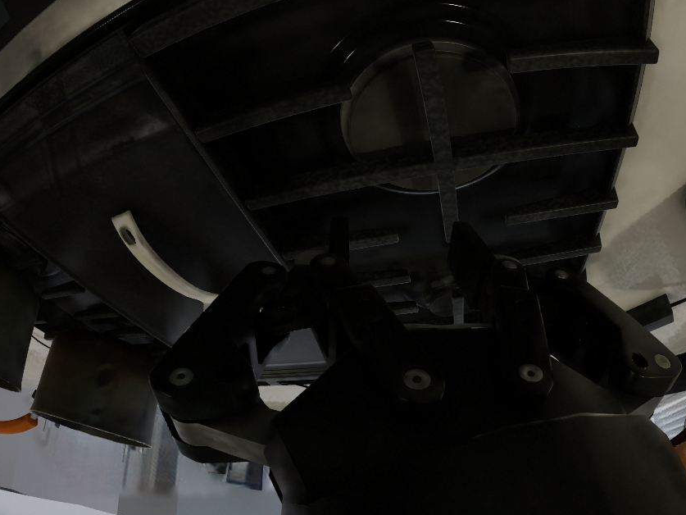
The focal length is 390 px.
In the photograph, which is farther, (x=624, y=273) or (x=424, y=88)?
(x=624, y=273)

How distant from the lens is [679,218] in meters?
0.285

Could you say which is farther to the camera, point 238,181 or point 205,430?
point 238,181

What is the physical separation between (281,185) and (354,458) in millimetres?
195

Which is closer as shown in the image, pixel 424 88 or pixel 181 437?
pixel 181 437

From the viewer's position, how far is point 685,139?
0.686 feet

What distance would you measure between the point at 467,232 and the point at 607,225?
24.5 cm

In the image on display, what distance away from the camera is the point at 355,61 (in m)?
0.205

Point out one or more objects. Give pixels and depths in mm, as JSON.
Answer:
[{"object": "large dark pot", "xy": [82, 377], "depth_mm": 389}, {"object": "spoon", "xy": [152, 260], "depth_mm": 265}]

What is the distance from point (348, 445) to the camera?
0.215 feet

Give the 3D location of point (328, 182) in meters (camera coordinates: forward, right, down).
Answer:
(0.226, -0.009, -0.044)

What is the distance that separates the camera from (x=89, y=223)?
0.864ft

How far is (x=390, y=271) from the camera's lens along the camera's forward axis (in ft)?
1.047

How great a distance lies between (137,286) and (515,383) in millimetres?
362

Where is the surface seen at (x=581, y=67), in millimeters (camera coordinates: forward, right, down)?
(196, 154, -121)

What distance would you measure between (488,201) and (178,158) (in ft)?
0.798

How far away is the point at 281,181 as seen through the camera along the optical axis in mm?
238

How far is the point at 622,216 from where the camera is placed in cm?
28.8
